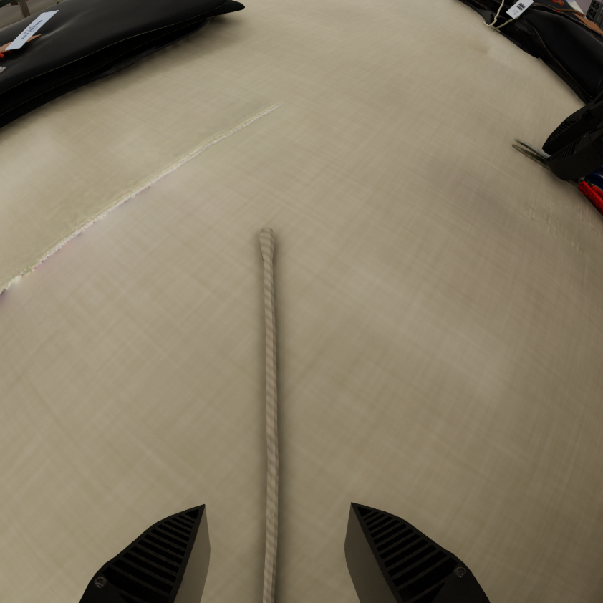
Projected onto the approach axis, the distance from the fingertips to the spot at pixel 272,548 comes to 2.6cm.
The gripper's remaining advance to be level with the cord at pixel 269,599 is 1.1cm.
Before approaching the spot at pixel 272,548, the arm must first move 0.1cm left and 4.1cm down.
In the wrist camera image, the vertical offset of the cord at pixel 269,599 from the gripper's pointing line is 6.4cm down.
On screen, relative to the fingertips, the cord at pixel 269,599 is lower.
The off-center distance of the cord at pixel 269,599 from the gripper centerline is 0.2cm left.
